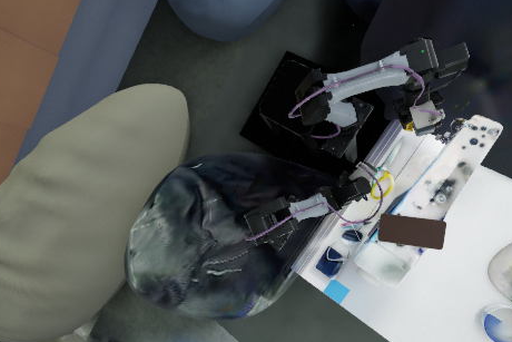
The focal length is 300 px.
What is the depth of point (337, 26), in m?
1.848
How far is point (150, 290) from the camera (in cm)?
167.4
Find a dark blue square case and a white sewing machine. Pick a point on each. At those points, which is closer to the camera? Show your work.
Dark blue square case: at (333, 266), depth ≈ 111.2 cm
White sewing machine: at (432, 179), depth ≈ 81.3 cm
Comparison: 81.3 < 111.2
Closer: white sewing machine
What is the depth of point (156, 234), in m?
1.642
